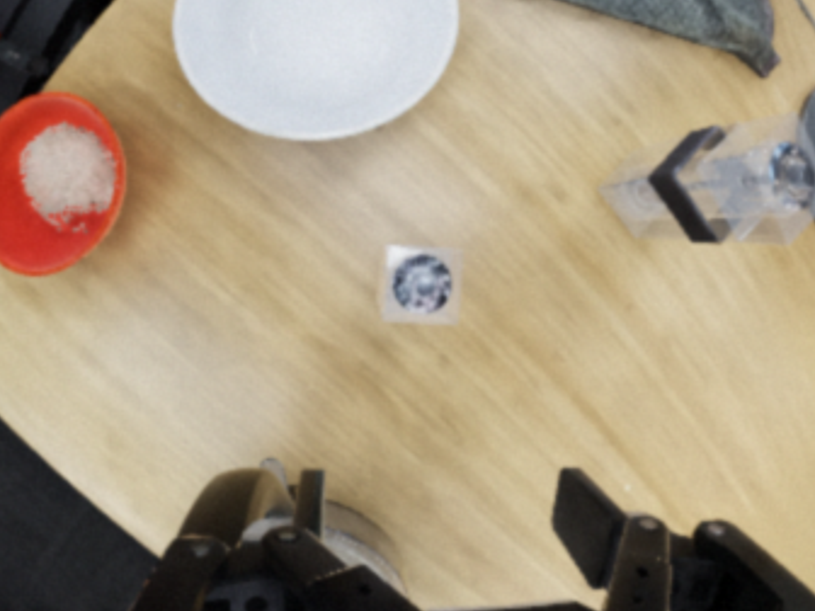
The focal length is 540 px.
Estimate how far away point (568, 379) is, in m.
0.34
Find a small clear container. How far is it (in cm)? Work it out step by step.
Location: (430, 292)
Edge pixels: (378, 281), (460, 287)
Span in the image = √((460 - 378)² + (287 - 281)²) = 82 px
Actual span ≈ 3.9 cm
Distance = focal length · actual span / span in the image = 540 · 3.9 / 82 = 25.7 cm
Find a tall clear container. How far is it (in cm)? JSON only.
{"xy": [760, 192], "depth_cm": 16.5}
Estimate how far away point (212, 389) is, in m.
0.35
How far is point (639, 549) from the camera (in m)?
0.10
